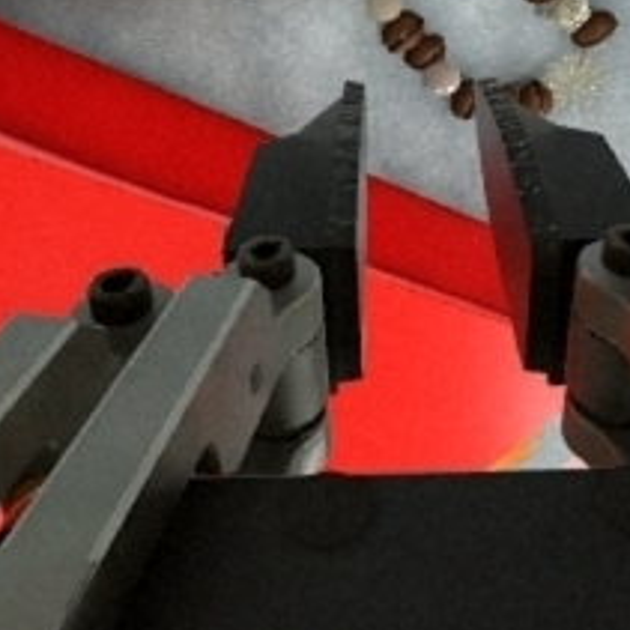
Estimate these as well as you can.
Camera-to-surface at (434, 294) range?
about 20.0 cm

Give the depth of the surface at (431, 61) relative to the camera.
about 19.2 cm

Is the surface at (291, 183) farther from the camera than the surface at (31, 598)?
yes

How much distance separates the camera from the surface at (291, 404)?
about 8.3 cm

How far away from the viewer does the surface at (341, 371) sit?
about 9.3 cm

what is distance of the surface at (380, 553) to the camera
about 5.2 cm

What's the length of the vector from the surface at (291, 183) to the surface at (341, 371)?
about 2.3 cm

